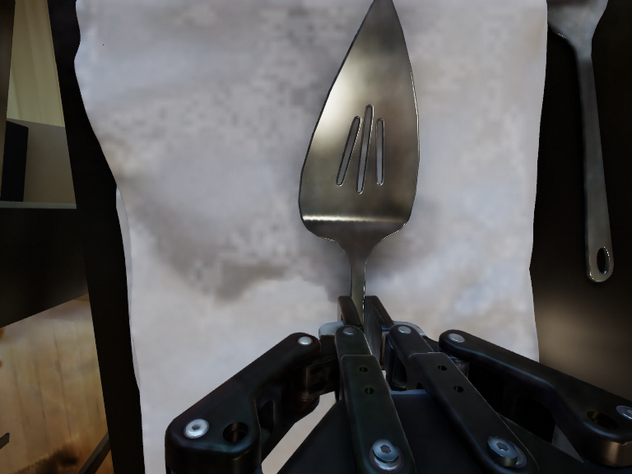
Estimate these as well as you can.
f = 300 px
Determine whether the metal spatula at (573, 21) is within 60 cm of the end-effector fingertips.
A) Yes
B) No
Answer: A
